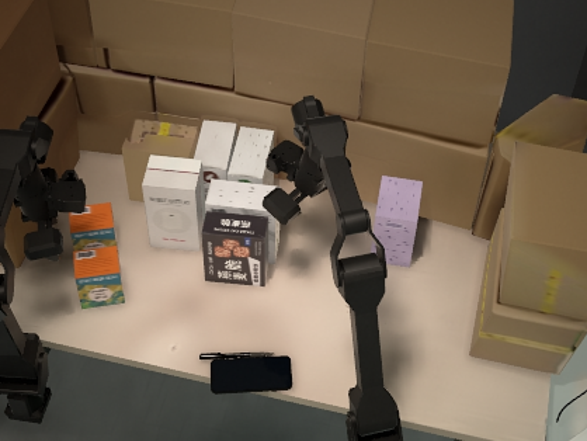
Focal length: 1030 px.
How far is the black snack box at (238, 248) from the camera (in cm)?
199.7
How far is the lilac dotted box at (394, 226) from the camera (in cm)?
213.2
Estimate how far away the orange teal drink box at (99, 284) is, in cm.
204.2
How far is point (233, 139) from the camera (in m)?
2.10
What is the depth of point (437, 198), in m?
2.15
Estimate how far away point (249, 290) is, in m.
2.06
